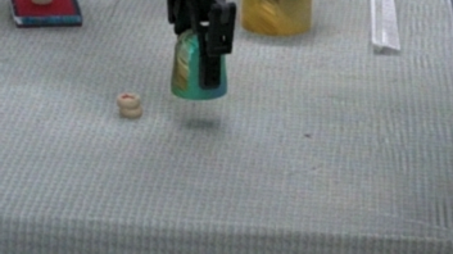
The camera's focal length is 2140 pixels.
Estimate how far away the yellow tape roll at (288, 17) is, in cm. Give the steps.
Real size: about 8.8 cm
Edges: (240, 10), (312, 10)
Size in pixels = 312 - 240 = 72 px
Distance from the camera = focal length * real size / size in pixels = 2140 * 8.8 / 72 = 261.6 cm
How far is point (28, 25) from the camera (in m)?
2.55
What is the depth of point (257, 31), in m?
2.57
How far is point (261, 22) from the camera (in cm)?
256.1
